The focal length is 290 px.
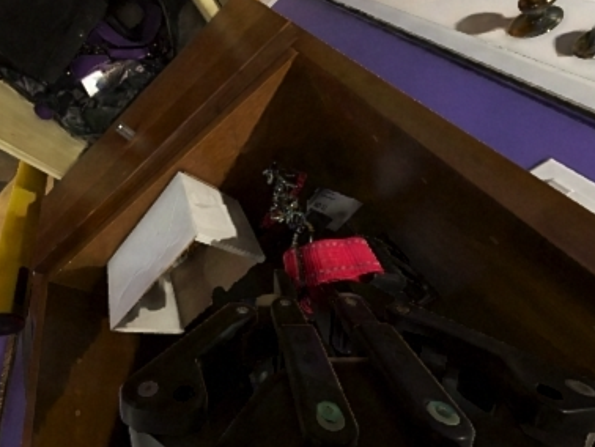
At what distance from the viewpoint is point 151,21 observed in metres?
0.394

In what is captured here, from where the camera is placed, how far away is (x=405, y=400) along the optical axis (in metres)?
0.076

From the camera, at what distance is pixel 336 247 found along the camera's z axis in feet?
0.521

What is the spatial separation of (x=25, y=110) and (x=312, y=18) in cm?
88.1

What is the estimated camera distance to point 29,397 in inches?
7.85

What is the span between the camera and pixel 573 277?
5.04 inches

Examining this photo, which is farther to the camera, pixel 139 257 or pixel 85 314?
pixel 85 314

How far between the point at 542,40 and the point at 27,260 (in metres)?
1.006

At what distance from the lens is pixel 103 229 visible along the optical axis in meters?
0.258

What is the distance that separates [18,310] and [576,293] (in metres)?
0.626

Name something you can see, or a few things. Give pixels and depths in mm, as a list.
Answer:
- purple strap [101,51]: 394 mm
- white open box [142,268]: 239 mm
- pink collar [381,258]: 158 mm

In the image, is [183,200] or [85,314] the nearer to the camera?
[183,200]

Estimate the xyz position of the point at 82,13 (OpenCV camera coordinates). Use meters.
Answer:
(-0.290, -0.275, 0.340)

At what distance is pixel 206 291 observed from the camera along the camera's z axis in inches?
11.84

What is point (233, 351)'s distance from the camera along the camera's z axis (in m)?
0.111

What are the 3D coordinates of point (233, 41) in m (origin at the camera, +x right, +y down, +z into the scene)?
(-0.065, -0.161, 0.260)

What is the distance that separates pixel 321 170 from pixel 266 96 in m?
0.120

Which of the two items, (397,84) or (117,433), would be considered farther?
(397,84)
